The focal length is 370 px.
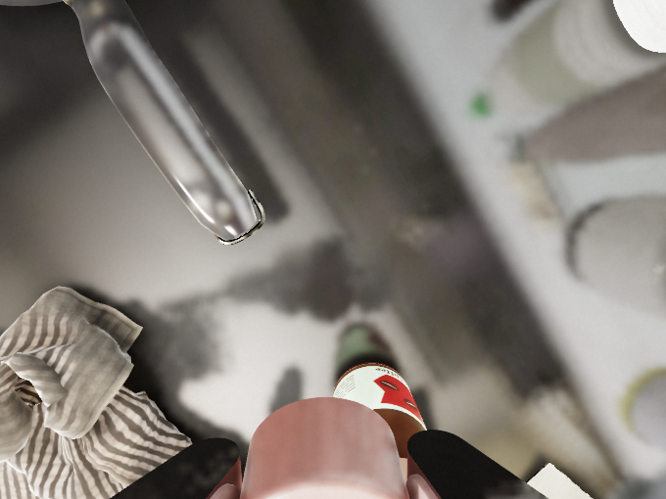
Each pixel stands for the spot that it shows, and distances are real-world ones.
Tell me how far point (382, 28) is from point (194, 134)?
13.9cm

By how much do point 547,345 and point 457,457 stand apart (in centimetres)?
16.9

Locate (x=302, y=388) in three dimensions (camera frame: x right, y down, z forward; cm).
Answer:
(-2.1, 9.6, 24.8)

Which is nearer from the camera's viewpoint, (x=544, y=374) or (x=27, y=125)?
(x=27, y=125)

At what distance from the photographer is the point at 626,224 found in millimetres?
236

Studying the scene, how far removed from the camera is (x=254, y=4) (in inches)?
8.51

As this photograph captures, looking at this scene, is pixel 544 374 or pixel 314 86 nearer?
pixel 314 86

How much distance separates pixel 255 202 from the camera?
17.1cm

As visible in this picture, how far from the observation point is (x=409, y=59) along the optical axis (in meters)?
0.221

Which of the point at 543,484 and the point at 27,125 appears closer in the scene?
the point at 27,125

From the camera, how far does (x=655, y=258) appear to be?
239 mm

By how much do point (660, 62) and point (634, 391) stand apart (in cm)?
21.3

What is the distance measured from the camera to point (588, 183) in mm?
232

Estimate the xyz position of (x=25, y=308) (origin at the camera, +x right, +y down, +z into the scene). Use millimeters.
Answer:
(-202, 39, 238)

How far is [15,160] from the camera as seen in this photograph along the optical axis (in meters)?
0.226

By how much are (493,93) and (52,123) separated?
0.877 ft

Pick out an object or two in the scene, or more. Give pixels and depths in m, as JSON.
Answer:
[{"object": "pot", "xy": [191, 148], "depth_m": 0.145}]

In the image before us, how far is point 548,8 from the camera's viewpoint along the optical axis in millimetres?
218
